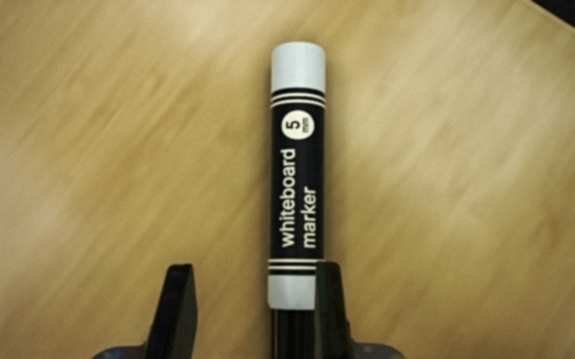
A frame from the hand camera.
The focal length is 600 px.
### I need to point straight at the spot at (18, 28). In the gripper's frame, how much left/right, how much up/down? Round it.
9 cm to the left / 4 cm up.

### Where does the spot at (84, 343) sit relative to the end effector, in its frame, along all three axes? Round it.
6 cm to the left / 4 cm down / 2 cm forward.

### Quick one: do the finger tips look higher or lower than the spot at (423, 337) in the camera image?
Higher.

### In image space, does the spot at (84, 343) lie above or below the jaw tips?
Below.

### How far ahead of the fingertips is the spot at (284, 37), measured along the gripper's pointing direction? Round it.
9 cm.

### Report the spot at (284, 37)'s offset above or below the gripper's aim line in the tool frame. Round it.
4 cm up.

